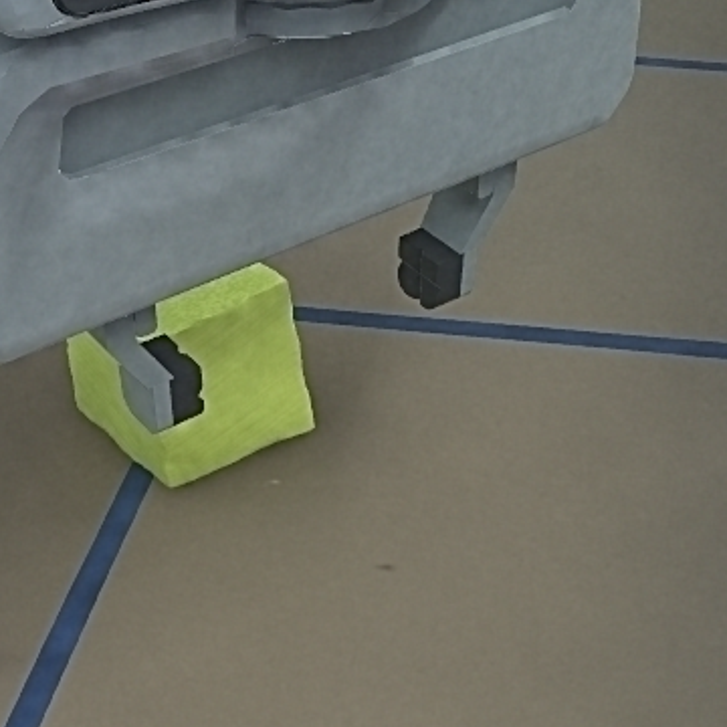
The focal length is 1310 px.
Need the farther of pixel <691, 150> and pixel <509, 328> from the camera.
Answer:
The more distant is pixel <691, 150>.
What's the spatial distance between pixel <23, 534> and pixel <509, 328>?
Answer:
Best guess: 19.9 cm.
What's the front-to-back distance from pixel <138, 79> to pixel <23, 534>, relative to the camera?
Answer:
Estimated 14.7 cm.
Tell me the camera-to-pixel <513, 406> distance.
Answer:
Roughly 46.4 cm.
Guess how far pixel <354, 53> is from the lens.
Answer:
Maybe 30.2 cm.
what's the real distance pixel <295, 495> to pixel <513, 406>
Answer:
About 8.9 cm, straight-line.
